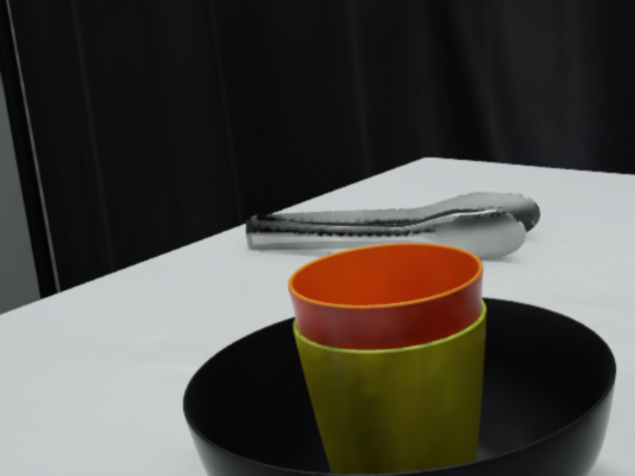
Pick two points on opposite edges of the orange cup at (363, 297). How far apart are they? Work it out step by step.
Physical span: about 7.2 cm
Endpoints: (292, 304), (482, 288)
Span in the image = sqrt((482 - 292)^2 + (304 - 288)^2) = 191 px
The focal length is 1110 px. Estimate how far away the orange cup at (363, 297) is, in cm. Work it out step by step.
Depth = focal length * physical span / span in the image = 1110 * 7.2 / 191 = 41.8 cm
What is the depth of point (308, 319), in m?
0.415
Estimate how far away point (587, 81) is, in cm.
122.6
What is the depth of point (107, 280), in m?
0.833
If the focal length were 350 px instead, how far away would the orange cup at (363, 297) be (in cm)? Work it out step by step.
Depth = focal length * physical span / span in the image = 350 * 7.2 / 191 = 13.2 cm
